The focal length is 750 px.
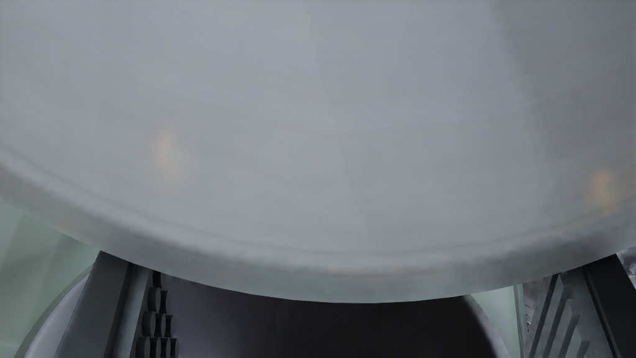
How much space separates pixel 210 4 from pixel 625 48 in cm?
4.1

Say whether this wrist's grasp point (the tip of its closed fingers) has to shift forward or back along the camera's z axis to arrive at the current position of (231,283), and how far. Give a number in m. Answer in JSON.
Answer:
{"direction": "back", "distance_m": 0.020}

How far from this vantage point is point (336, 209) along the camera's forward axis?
79mm

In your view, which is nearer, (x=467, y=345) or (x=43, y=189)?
(x=43, y=189)

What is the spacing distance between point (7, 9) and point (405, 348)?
0.16m

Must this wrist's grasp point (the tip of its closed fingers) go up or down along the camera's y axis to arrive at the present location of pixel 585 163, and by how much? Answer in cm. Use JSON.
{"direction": "up", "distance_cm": 1.8}

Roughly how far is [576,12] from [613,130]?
1.3cm

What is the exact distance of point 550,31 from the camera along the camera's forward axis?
0.243 ft

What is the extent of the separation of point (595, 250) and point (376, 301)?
2.6 centimetres

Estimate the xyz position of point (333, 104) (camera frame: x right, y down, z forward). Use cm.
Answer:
(0.2, -0.8, 7.6)

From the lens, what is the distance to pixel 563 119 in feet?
0.25

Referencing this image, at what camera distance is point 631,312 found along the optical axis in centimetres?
9.0

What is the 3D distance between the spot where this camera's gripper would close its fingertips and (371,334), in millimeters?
112

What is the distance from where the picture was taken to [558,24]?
74mm

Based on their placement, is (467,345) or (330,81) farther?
(467,345)

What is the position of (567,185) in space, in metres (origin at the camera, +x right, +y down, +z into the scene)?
(0.026, 0.001, 0.078)

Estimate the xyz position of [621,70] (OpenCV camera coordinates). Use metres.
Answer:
(0.030, -0.011, 0.075)

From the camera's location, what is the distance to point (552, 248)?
3.17 inches

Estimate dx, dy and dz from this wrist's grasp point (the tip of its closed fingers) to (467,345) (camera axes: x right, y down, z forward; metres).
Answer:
(0.038, 0.031, 0.106)

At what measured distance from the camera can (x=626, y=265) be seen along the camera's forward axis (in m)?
0.34

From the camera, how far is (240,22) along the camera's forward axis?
74 mm

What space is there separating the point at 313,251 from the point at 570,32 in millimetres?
34

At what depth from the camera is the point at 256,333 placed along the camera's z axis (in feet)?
0.70
